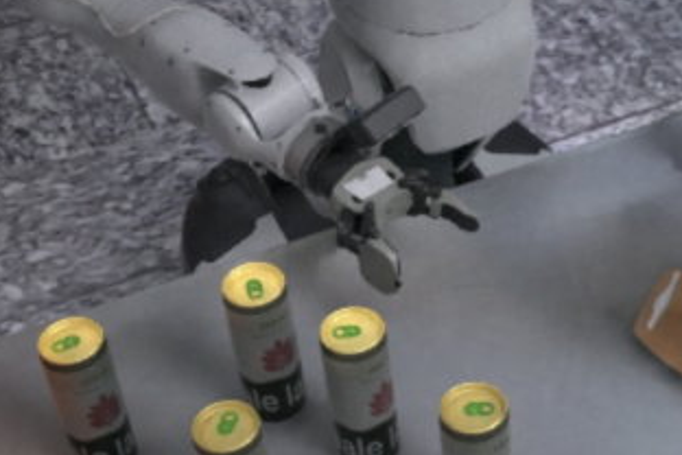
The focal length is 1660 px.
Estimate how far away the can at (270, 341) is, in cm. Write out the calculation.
Actual size ≈ 5.6 cm
Edge pixels: (233, 349), (297, 336)
Size in the image = √((297 - 233)² + (349 - 336)²) = 65 px
Depth = focal length × actual size / size in the image = 1660 × 5.6 / 65 = 143.0 cm
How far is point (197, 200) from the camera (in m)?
2.507
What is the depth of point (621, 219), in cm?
170.7
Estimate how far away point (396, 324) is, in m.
1.608
